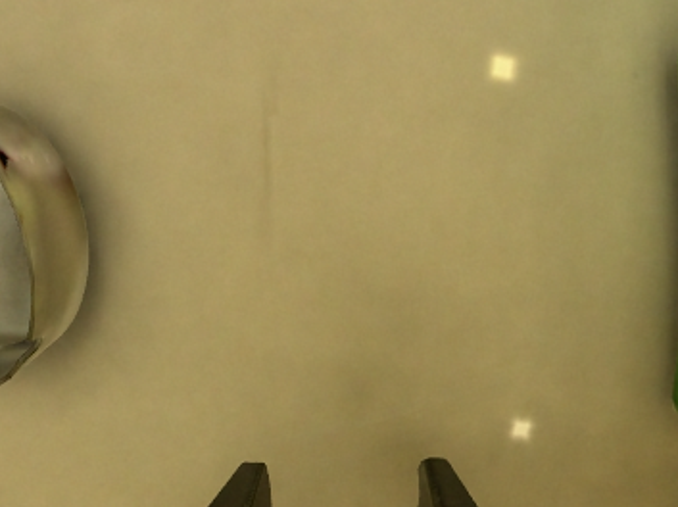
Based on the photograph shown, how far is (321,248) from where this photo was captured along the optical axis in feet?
0.43

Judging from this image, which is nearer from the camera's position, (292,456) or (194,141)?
(194,141)

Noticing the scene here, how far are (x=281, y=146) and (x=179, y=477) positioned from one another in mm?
115

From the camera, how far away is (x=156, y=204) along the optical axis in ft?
0.42

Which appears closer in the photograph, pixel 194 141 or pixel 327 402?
pixel 194 141

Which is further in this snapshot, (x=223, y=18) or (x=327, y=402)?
(x=327, y=402)

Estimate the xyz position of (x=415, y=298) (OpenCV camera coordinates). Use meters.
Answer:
(0.021, 0.012, 0.135)

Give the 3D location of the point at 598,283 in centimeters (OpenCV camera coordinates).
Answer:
(7.5, 1.0, 13.3)

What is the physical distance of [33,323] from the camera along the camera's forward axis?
0.11 meters

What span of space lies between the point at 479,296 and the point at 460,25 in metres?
0.07

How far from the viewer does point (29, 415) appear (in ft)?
0.50

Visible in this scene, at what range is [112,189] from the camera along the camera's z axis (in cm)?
12.8

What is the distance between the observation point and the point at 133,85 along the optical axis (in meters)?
0.12

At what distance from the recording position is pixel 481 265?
0.432 ft

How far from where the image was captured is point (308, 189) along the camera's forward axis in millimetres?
127

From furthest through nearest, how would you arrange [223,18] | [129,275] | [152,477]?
[152,477] > [129,275] > [223,18]

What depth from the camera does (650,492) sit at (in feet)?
0.52

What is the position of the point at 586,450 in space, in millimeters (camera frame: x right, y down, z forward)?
(84, 69, 150)

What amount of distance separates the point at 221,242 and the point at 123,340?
0.05 m

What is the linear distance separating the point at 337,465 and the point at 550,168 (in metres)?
0.11

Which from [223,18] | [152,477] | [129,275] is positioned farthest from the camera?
[152,477]

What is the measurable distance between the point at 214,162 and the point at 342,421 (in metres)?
0.08

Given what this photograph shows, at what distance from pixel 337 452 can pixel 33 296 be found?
98 mm
